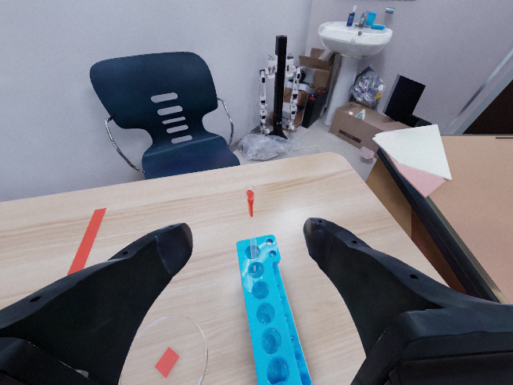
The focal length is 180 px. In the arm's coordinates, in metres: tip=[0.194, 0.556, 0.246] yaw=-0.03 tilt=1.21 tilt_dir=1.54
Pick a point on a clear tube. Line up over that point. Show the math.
Clear tube: pixel (249, 195)
Spot straight below the gripper: (257, 284)
Offset right in the picture ≈ -0.001 m
Offset up in the picture ≈ 0.034 m
Picture right, in the arm's axes = (cos(yaw), sin(yaw)) = (cos(-0.03), sin(-0.03)) = (1.000, -0.030)
Picture up, in the arm's axes = (-sin(yaw), cos(yaw)) = (0.030, 1.000)
Move = offset right * picture right + offset up * picture up = -0.001 * (1.000, -0.030) + 0.034 * (0.030, 1.000) = (0.000, 0.034) m
New position = tip + move = (0.194, 0.556) + (0.000, 0.034) = (0.194, 0.590) m
Length of the move = sqrt(0.000^2 + 0.034^2) = 0.034 m
Lined up already (within 0.02 m)? 0.034 >= 0.02, so no
